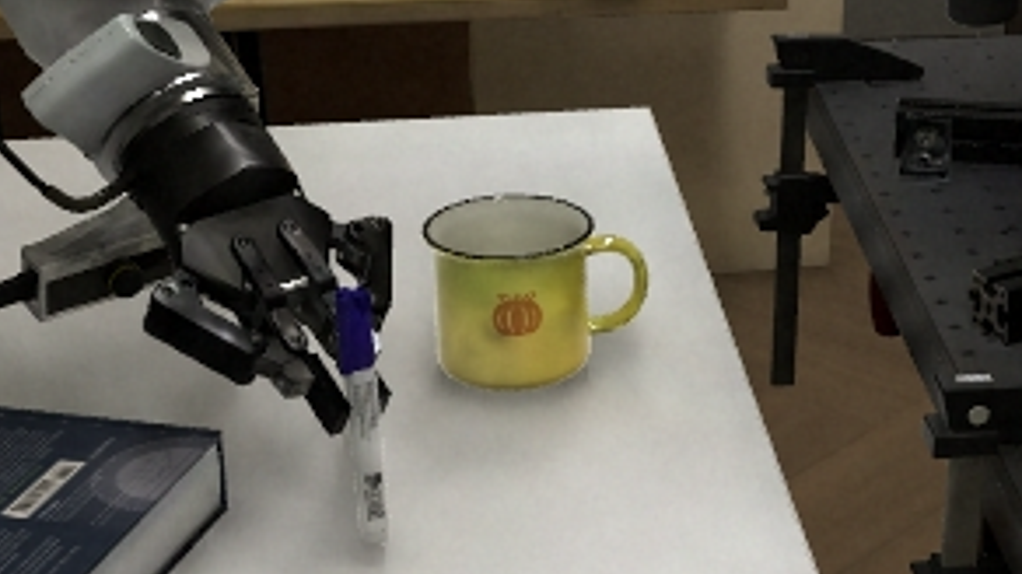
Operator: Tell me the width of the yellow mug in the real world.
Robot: approximately 12.3 centimetres
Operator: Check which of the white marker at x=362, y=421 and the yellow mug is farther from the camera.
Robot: the yellow mug
